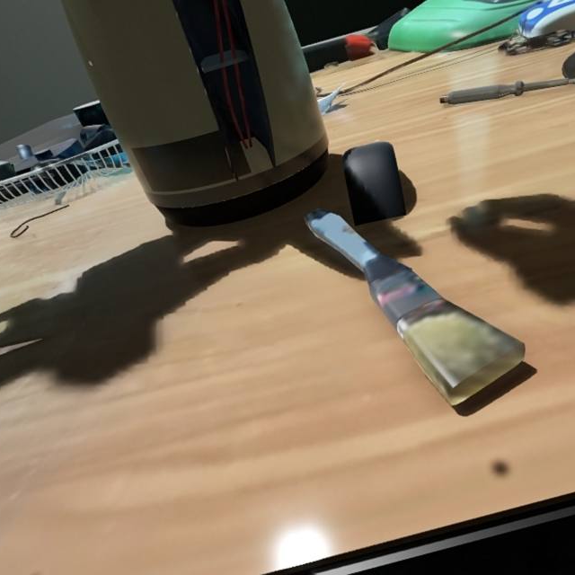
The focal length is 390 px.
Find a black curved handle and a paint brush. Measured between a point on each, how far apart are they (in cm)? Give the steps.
Black curved handle: at (369, 176), depth ~ 23.1 cm
Paint brush: at (419, 322), depth ~ 14.1 cm
Difference in the image plane ~ 7.9 cm
Depth difference = 23.1 - 14.1 = 9.0 cm
Straight-line distance = sqrt(difference in the image plane**2 + depth difference**2) = sqrt(7.9**2 + 9.0**2) = 12.0 cm
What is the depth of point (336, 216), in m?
0.229
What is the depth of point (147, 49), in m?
0.214
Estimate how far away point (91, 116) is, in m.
0.541
